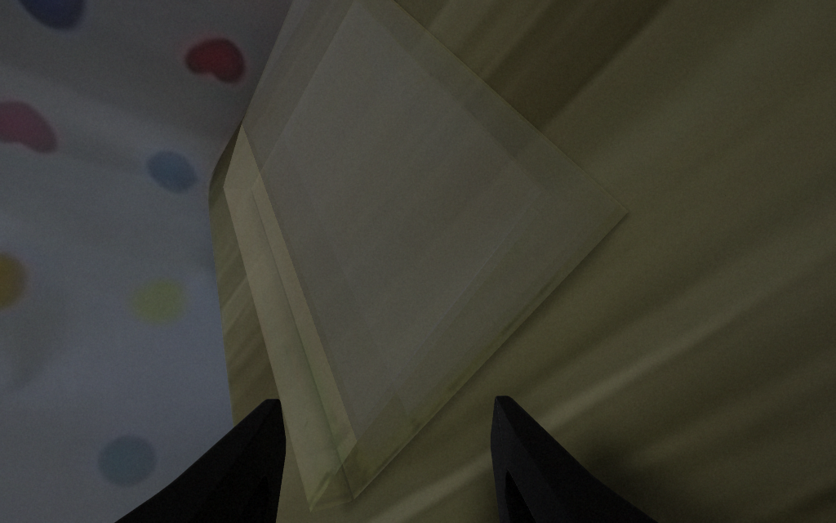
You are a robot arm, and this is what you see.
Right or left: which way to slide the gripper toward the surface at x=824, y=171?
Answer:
right
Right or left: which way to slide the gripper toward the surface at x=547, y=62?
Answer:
right
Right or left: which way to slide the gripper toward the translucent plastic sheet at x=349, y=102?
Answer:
left
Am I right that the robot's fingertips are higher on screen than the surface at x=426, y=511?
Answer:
yes
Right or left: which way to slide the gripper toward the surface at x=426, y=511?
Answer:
right
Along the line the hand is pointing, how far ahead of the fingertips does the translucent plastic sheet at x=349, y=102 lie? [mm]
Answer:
128
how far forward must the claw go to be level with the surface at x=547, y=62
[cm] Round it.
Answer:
10
